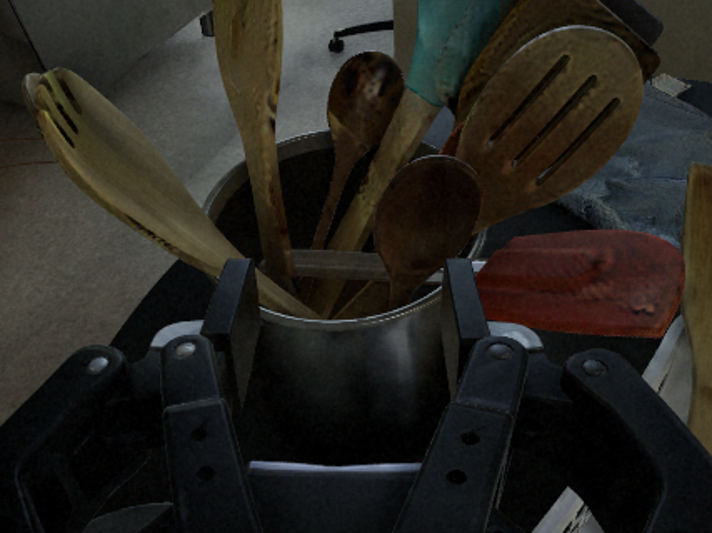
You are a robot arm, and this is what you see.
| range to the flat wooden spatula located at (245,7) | 30.9 cm |
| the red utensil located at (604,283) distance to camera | 20.8 cm |
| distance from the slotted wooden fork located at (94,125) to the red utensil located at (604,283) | 19.5 cm |
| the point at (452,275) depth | 15.6 cm |
